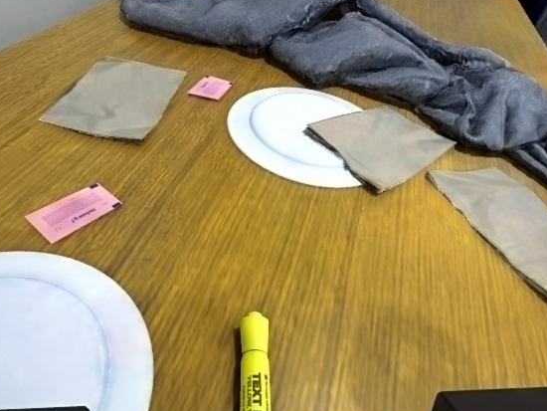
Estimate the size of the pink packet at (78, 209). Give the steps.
Physical span ≈ 6.0 cm
Opposite edges: (37, 230), (110, 194)
Span in the image = sqrt((110 - 37)^2 + (230 - 194)^2) = 81 px
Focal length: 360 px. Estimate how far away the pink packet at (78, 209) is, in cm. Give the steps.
Distance from the camera = focal length * physical span / span in the image = 360 * 6.0 / 81 = 26.7 cm
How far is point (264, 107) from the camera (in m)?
0.40
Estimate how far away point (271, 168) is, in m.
0.35
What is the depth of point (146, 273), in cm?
25.8
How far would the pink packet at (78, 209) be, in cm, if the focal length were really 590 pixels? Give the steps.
Distance from the camera = focal length * physical span / span in the image = 590 * 6.0 / 81 = 43.7 cm
